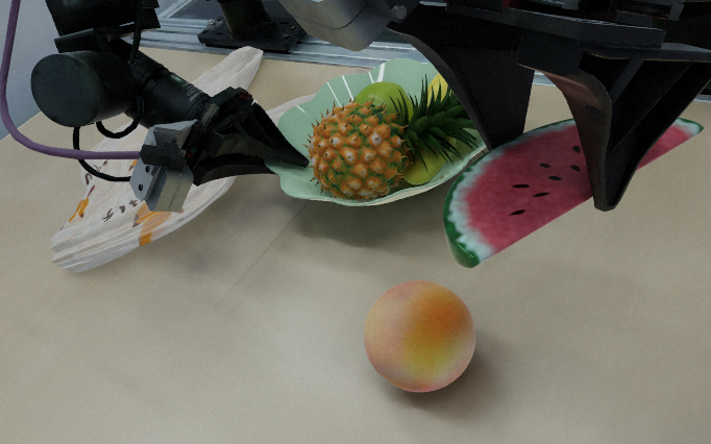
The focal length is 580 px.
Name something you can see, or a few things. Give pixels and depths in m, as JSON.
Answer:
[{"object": "watermelon slice", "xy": [542, 192], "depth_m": 0.275}, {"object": "pineapple", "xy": [351, 132], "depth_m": 0.502}, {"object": "peach", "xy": [403, 348], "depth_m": 0.371}]

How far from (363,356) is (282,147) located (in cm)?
23.7

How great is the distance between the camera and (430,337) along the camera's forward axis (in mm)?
369

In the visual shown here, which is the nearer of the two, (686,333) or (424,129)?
(686,333)

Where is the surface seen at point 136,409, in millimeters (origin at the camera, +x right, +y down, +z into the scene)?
(-178, 152, 472)

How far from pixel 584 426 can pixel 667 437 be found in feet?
0.153

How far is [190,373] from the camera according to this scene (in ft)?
1.586

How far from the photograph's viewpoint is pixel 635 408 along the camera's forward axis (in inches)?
14.59

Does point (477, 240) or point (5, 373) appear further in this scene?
point (5, 373)

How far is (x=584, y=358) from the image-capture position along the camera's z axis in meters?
0.403

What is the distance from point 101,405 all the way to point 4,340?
16.7 cm

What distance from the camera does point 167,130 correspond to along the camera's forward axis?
470mm

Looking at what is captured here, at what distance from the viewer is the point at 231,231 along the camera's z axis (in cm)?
60.1

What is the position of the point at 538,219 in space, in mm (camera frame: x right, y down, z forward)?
(82, -1, 262)

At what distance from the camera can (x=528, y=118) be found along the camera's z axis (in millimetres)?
606

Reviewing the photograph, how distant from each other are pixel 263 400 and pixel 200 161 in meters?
0.213

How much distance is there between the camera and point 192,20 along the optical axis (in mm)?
1049
